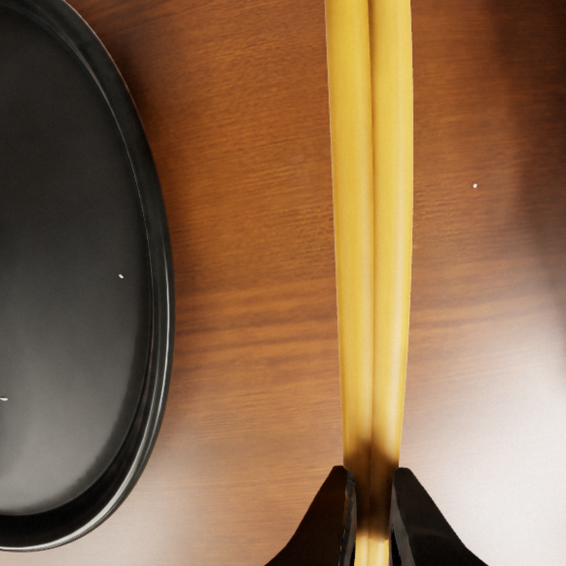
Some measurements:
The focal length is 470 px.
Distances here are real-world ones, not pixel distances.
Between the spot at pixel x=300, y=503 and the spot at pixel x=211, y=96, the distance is 207 millimeters.
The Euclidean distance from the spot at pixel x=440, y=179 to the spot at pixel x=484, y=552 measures 215 millimeters.
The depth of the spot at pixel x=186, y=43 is 194 millimeters.
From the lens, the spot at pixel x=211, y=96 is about 198 millimeters away.
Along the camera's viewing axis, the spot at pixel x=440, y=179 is 195 millimeters out.
